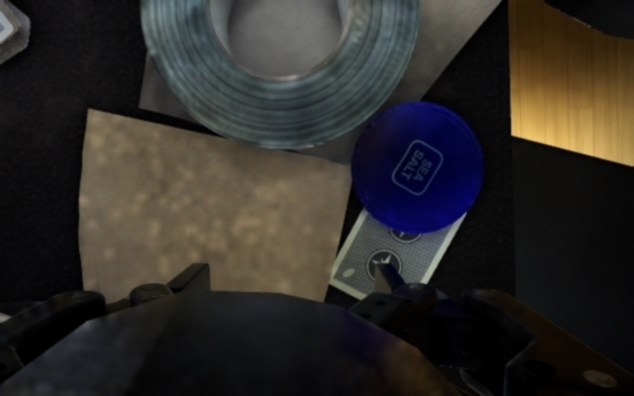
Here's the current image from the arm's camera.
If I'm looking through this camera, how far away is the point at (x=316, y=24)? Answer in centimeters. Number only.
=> 27.4
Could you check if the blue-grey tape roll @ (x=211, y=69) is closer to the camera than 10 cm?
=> no
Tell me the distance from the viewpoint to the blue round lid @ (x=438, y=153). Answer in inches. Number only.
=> 10.8
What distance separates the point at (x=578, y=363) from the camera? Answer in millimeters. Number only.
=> 82
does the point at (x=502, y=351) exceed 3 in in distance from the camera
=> yes
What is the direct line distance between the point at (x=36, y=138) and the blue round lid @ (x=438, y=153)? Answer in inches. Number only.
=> 10.6
